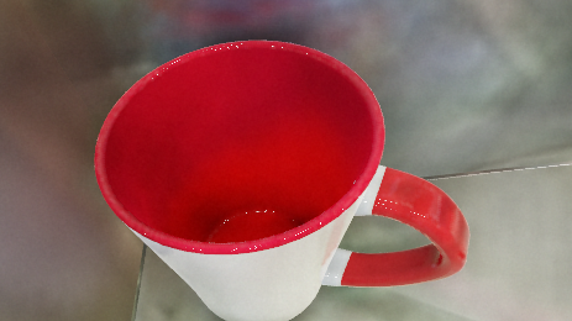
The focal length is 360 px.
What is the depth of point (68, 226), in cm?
14.3
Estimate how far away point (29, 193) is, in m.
0.123
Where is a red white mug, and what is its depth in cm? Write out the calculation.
Pixel: (298, 145)
Opposite edges: (174, 59), (342, 286)
Apparent size = √((342 - 174)² + (286 - 59)²) = 282 px
Actual size ≈ 12.2 cm
Distance from the camera = focal length · actual size / apparent size = 360 · 12.2 / 282 = 15.6 cm
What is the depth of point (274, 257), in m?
0.091
